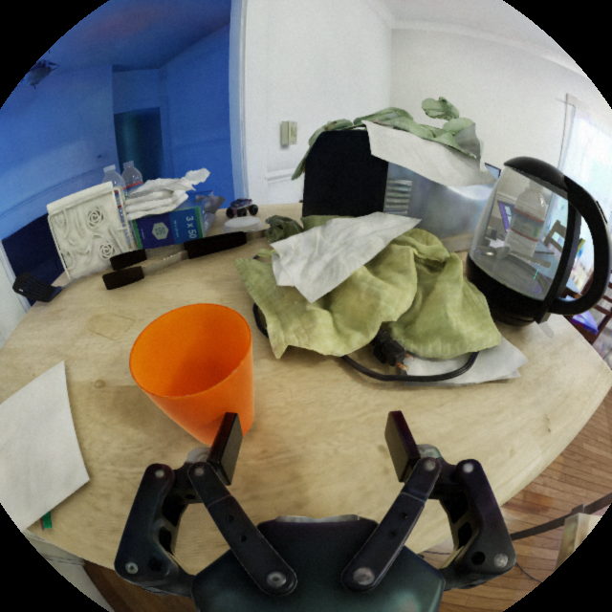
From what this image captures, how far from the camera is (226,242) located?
42.0 centimetres

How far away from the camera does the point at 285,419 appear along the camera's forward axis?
7.18 inches

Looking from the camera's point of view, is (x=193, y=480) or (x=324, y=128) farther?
(x=324, y=128)

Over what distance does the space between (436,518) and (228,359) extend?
0.642ft

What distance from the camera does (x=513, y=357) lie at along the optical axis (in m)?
0.19

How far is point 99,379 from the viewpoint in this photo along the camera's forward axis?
0.634ft

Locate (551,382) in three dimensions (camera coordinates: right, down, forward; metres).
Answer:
(0.293, 0.091, 0.186)

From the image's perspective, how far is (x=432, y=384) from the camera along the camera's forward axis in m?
0.20

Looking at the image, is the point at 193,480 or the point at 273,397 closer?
the point at 193,480

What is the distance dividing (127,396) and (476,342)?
33.7 centimetres

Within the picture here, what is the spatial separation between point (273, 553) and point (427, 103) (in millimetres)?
526

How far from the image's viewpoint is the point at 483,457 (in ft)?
0.46

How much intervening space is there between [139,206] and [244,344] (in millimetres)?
426

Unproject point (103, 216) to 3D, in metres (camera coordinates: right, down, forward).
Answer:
(-0.382, -0.169, 0.344)

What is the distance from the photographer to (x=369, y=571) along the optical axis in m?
0.04

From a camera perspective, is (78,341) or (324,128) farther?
(324,128)

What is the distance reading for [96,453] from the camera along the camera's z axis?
13.2 cm

